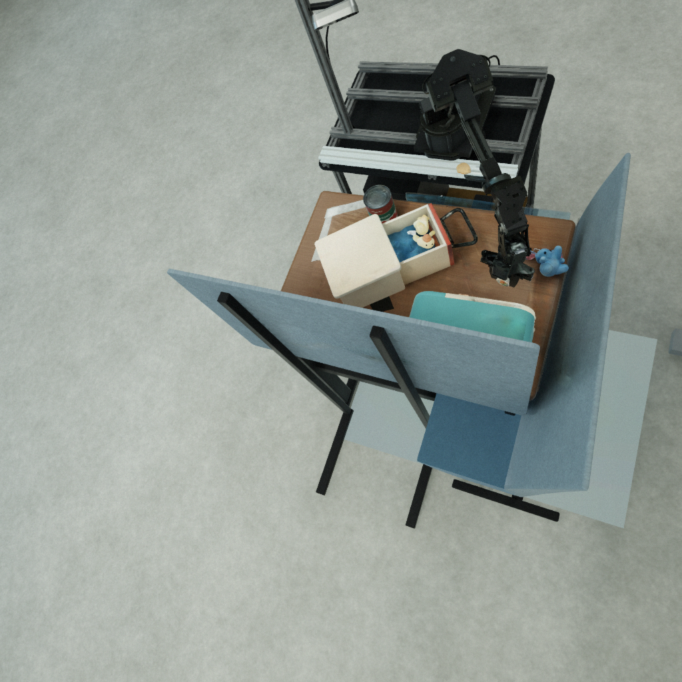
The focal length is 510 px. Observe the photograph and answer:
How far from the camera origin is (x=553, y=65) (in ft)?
6.683

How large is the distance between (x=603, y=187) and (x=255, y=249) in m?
1.413

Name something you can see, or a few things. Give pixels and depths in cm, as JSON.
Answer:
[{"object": "yellow plush toy", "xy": [426, 242], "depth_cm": 105.4}, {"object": "cream box", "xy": [356, 278], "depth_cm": 103.8}, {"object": "blue elephant", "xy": [549, 267], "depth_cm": 99.1}]

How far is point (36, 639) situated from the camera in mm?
1758

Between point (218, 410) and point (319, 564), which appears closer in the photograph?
point (319, 564)

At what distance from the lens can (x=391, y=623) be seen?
1474mm

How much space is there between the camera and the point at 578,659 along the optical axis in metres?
1.325

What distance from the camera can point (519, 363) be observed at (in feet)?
2.558

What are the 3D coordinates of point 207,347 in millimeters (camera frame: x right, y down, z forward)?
(-523, 27, 2002)

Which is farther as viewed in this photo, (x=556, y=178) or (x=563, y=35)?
(x=563, y=35)

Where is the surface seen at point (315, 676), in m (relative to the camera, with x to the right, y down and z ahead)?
(-0.074, 0.971, 1.479)

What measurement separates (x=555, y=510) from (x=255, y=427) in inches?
39.43

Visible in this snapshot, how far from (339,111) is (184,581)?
1514mm

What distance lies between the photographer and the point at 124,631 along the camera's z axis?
1682 millimetres

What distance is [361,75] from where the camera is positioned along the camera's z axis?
140.4 cm

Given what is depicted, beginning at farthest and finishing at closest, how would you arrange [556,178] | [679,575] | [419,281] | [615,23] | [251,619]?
[615,23], [556,178], [251,619], [679,575], [419,281]

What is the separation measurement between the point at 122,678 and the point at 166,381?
0.987m

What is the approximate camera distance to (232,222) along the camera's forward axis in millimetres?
2206
